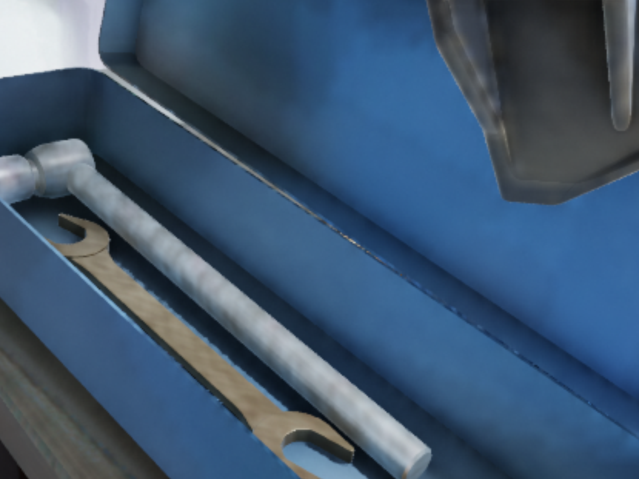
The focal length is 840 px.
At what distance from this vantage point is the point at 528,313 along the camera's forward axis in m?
0.271

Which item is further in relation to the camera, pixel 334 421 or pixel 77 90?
pixel 77 90

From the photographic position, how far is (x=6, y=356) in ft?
0.956

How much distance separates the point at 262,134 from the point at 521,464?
166mm

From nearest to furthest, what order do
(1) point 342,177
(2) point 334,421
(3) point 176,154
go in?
1. (2) point 334,421
2. (1) point 342,177
3. (3) point 176,154

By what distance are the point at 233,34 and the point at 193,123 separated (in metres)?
0.041

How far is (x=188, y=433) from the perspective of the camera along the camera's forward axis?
9.12 inches

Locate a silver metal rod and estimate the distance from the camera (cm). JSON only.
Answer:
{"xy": [388, 448], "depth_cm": 25.3}

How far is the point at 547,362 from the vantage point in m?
0.253

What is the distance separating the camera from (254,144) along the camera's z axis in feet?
1.141

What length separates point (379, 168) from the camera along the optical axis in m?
0.306

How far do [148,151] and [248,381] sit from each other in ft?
0.427

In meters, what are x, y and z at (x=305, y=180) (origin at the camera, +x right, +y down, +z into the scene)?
(-0.005, -0.023, 0.328)

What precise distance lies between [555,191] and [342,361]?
0.503 feet

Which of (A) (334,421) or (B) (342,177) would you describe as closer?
(A) (334,421)

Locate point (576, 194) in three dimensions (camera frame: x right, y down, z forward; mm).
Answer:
(51, -9, 163)

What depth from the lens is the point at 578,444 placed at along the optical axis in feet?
0.798

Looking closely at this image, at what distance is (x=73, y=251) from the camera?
32.5 cm
